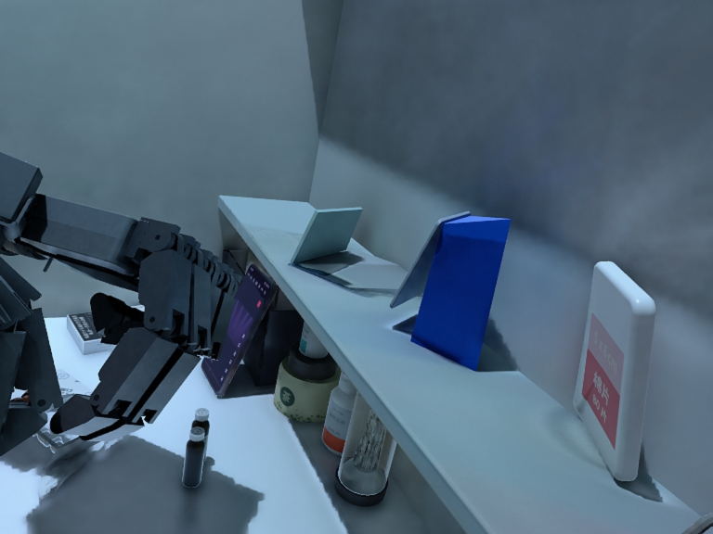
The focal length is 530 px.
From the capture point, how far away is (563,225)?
417 millimetres

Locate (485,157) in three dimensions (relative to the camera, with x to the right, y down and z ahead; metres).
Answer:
(0.121, -0.104, 0.498)

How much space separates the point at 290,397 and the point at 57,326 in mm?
361

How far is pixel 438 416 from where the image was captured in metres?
0.364

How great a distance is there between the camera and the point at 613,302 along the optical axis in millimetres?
329

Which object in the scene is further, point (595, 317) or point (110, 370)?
point (595, 317)

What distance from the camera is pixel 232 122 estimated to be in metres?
0.764

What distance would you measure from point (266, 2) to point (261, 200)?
27.7cm

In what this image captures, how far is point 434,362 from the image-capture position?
1.430 ft

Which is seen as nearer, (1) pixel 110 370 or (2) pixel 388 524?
(1) pixel 110 370

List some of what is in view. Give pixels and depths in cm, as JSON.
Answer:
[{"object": "blue sign stand", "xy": [459, 256], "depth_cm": 43.0}]

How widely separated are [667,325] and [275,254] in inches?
15.59

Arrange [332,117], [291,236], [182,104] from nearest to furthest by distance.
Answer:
[291,236], [182,104], [332,117]

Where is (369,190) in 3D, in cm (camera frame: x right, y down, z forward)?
(1.6, -10.0, 69.1)

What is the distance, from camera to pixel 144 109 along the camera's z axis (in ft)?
2.321

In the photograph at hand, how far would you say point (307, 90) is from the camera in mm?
794

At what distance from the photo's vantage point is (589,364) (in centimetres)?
37.8

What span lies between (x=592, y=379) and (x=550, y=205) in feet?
0.465
